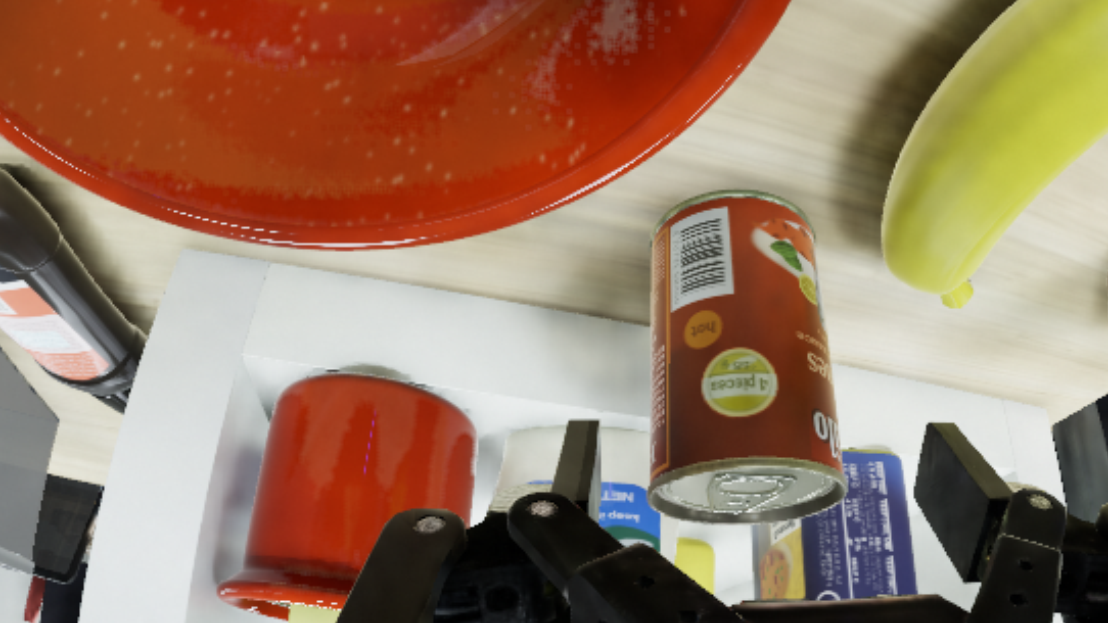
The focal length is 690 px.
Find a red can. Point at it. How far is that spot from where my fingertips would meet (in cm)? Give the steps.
Where the fingertips would meet: pixel (758, 441), depth ≈ 17.0 cm
Red can: pixel (726, 321), depth ≈ 17.5 cm
Ahead = object depth - fingertip depth = 17.5 - 17.0 = 0.5 cm
Right of the fingertips ≈ -0.7 cm
Down from the fingertips ≈ -3.0 cm
Distance = √(ahead² + right² + down²) = √(0.5² + (-0.7)² + (-3.0)²) = 3.1 cm
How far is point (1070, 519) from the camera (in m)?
0.12
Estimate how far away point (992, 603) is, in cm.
8.3
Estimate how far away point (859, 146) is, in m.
0.18
